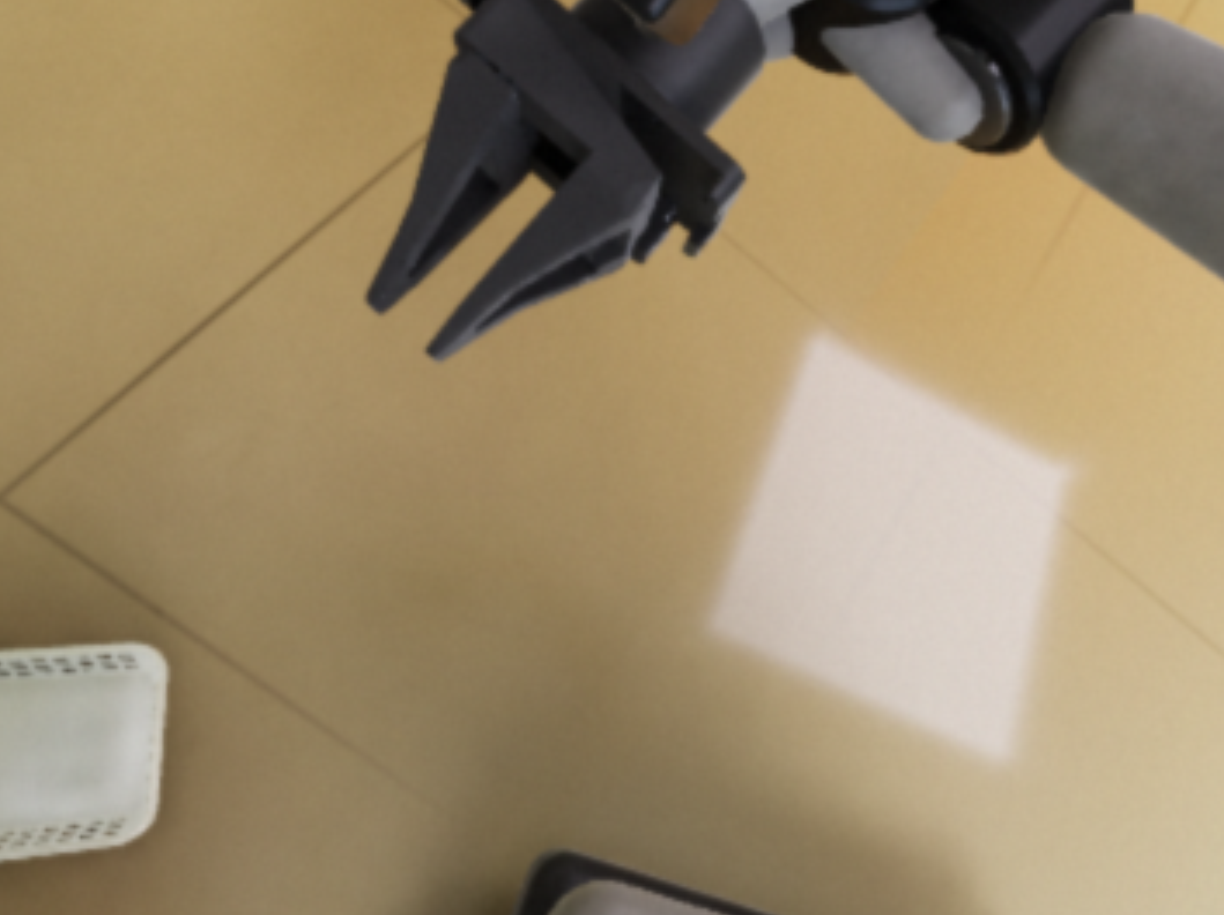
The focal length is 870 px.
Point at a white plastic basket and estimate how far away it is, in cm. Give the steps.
Location: (5, 757)
Edges: (0, 652), (11, 859)
Apparent size = sqrt((11 - 0)^2 + (859 - 652)^2) = 207 px
True size: about 13.1 cm
Depth = focal length * true size / apparent size = 870 * 13.1 / 207 = 55.1 cm
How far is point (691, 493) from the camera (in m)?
0.835
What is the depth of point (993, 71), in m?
0.287
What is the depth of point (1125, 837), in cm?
90.3
